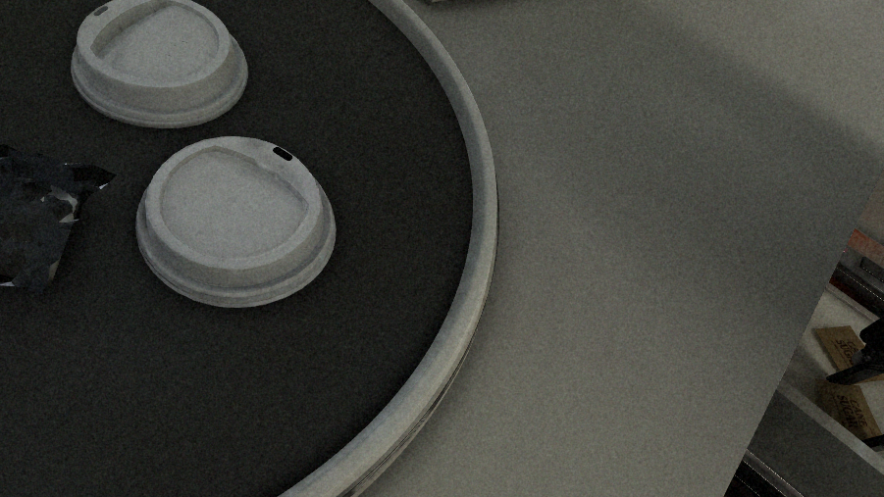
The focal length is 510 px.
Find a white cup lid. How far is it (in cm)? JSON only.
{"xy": [244, 202], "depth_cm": 23.1}
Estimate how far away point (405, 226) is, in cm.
26.4
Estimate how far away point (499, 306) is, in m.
0.279
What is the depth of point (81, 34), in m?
0.260
